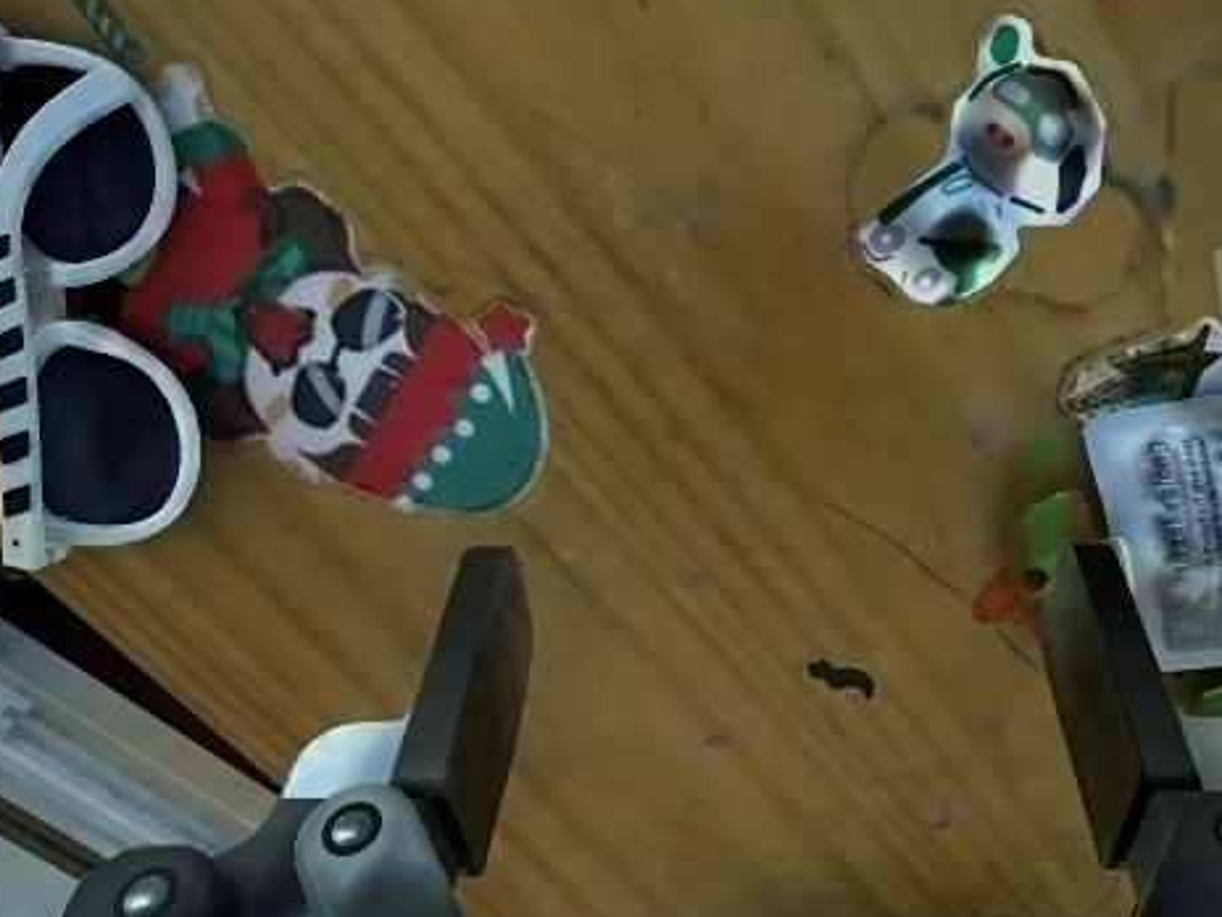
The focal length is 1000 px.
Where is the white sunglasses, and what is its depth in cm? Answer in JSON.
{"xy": [117, 430], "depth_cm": 24.5}
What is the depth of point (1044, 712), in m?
0.291
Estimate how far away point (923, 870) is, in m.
0.317
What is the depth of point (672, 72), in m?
0.222
